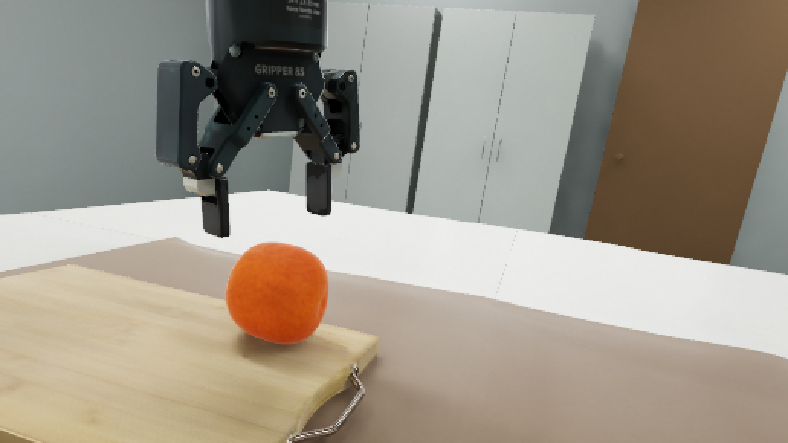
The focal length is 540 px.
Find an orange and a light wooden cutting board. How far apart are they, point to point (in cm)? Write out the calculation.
Orange: at (274, 275), depth ≈ 36.3 cm
Light wooden cutting board: at (211, 434), depth ≈ 27.3 cm
Gap across the image ≈ 8.2 cm
Depth gap = 36.3 − 27.3 = 9.0 cm
Total distance = √(gap across the image² + depth gap²) = √(8.2² + 9.0²) = 12.2 cm
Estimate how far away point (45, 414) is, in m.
0.27
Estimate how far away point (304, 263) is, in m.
0.37
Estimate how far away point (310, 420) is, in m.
0.33
